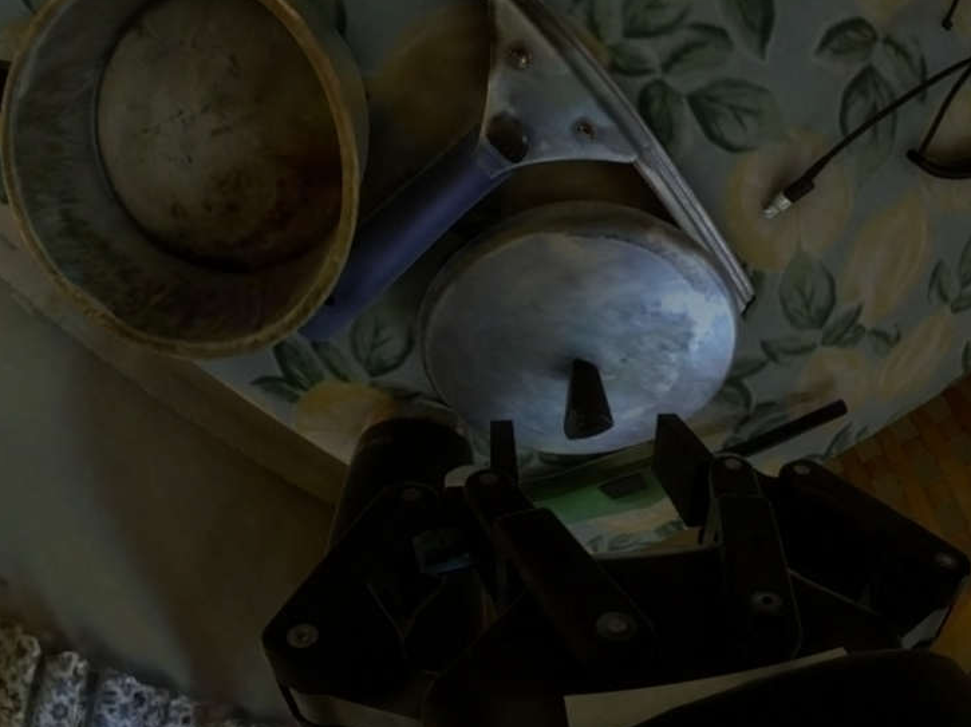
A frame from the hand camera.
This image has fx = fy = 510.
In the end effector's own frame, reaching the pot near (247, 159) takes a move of 13.8 cm left, 10.5 cm up and 6.1 cm forward.
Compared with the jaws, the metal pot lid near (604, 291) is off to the right.
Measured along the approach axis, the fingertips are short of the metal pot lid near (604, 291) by 5.1 cm.
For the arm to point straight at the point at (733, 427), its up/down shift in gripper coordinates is 6.1 cm down.
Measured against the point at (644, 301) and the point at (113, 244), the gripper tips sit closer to the point at (644, 301).
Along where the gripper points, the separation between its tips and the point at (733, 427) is 13.9 cm.
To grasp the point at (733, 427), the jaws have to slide right.
